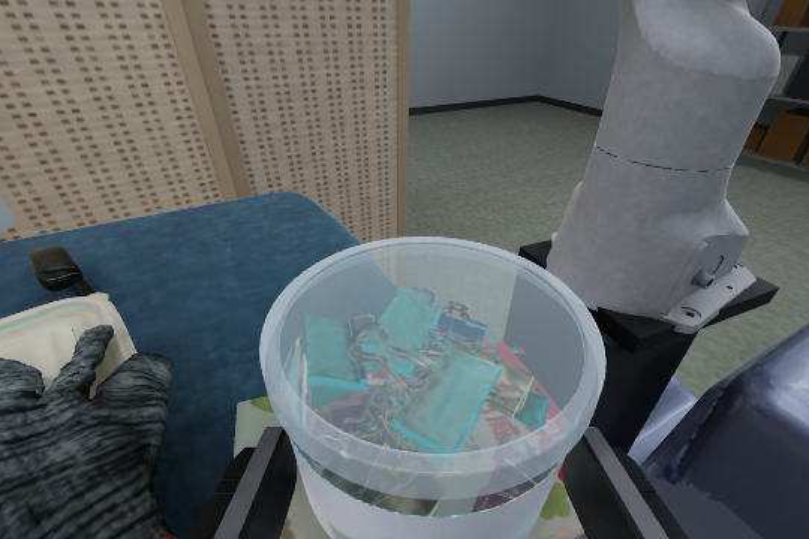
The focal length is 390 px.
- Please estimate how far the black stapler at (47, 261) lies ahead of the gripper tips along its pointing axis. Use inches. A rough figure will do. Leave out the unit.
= 10
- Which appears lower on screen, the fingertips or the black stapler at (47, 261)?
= the fingertips
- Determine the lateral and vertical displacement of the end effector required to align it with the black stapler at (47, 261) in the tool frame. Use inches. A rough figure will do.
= left 14, down 1
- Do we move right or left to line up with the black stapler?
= left
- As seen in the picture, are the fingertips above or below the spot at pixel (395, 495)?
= above
